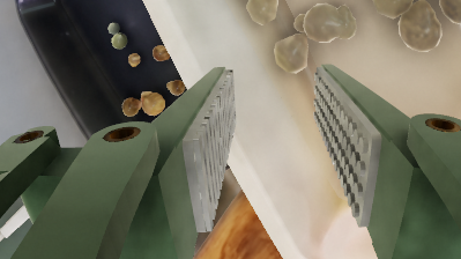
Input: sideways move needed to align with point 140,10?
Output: 12.5 cm to the left or so.
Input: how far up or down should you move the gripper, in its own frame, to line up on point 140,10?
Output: Point 140,10 is 3.7 cm up.
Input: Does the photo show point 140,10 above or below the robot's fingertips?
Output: In the photo, point 140,10 is above the robot's fingertips.
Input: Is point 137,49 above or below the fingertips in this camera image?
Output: Point 137,49 appears above the fingertips in the camera image.
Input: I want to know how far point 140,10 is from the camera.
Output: About 27.7 cm.
